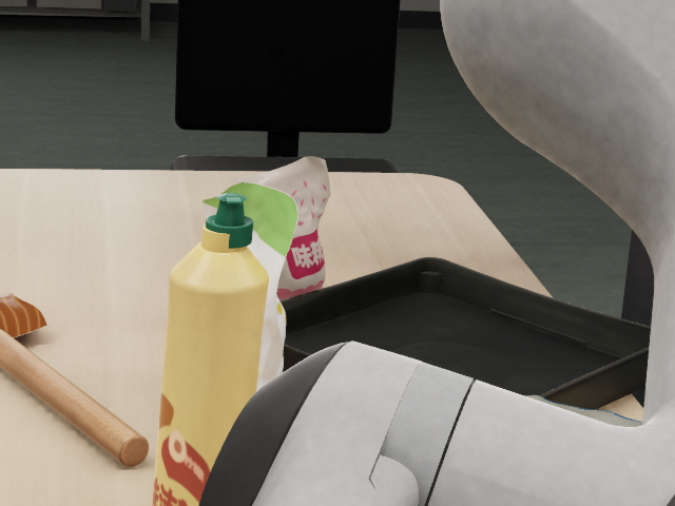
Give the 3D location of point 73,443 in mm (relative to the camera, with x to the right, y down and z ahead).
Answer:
(-196, 142, 1162)

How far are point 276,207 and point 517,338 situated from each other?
349 mm

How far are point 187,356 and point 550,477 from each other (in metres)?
0.502

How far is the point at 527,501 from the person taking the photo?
485 mm

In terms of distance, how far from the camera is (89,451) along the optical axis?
115.0 centimetres

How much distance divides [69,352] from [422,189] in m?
0.661

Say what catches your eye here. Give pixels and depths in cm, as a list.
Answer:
- wooden rolling pin (2, 343): 127.8 cm

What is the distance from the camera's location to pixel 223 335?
0.959m

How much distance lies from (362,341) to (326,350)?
0.854m

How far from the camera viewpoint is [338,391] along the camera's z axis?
50.4 cm

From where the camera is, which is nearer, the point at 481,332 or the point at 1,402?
the point at 1,402

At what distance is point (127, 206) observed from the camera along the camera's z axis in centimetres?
174.4

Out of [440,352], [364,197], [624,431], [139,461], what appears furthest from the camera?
[364,197]

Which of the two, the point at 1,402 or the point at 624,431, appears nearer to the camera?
the point at 624,431

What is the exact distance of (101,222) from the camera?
1680mm

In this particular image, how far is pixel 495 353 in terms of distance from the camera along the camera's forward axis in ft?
4.508

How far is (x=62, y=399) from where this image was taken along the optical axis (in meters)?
1.189

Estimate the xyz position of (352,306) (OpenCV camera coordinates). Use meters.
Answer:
(0.014, 0.049, 1.439)
